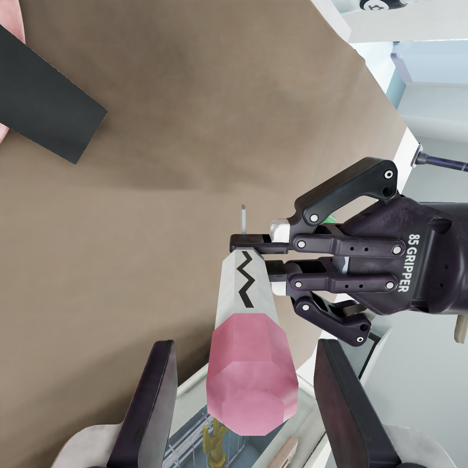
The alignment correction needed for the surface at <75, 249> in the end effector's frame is 137 millimeters left and 17 millimeters down.
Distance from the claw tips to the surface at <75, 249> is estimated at 199 millimeters.
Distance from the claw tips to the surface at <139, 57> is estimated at 230 millimeters.
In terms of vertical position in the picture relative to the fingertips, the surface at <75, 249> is further up.
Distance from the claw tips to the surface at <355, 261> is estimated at 115 millimeters.
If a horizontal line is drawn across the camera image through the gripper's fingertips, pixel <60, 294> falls above it.
